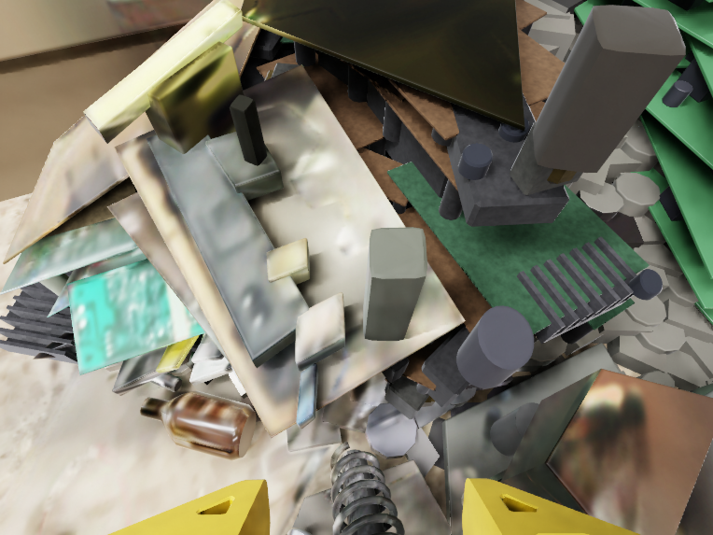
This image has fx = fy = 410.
Is the spot at x=56, y=259 out past 9 cm from the camera? (yes/no)
Yes
Checking: how far is the spot at x=140, y=299 from my camera right now in centimeters?
About 21.9 cm
Is it the spot at x=585, y=26 or the brown bottle @ x=221, y=425 that's farther from the camera?
The brown bottle @ x=221, y=425
Figure out whether the spot at x=608, y=239 or the spot at x=414, y=425 is nearer the camera.
The spot at x=608, y=239
Tell me how far into the scene the spot at x=538, y=231 sits, measured from the camera. I need it in centimeters.
About 17.9 cm
Depth reading at the spot at x=402, y=379 in centimeters?
About 19.1 cm
